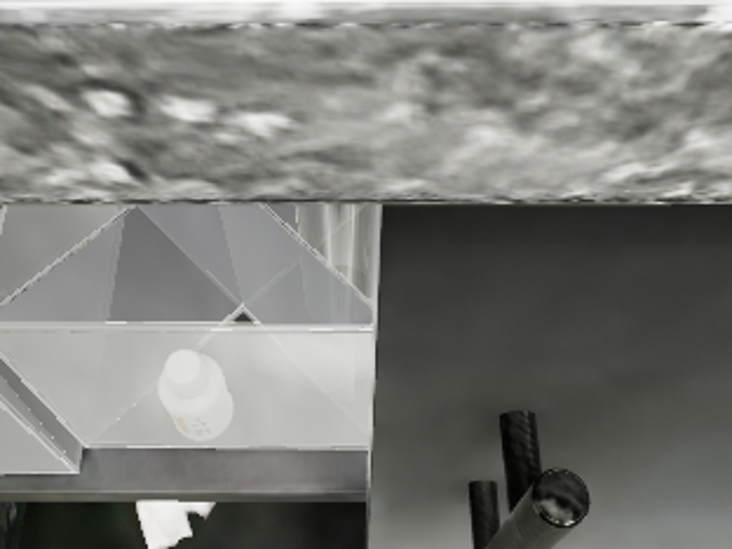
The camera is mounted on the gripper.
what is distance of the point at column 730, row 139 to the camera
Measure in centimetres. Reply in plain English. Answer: From where the picture was taken, the point at column 730, row 139 is about 9.7 cm away.
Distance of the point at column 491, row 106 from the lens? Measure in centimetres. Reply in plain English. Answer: The camera is separated from the point at column 491, row 106 by 9.1 cm.
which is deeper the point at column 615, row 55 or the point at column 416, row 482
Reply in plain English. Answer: Of the point at column 615, row 55 and the point at column 416, row 482, the one farther from the camera is the point at column 416, row 482.
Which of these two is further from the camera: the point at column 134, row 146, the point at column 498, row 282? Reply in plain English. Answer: Of the point at column 134, row 146 and the point at column 498, row 282, the more remote from the camera is the point at column 498, row 282.
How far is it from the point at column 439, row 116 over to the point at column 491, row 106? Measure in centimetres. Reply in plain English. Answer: Straight-line distance, the point at column 439, row 116 to the point at column 491, row 106: 0.6 cm.
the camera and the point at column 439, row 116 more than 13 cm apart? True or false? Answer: False
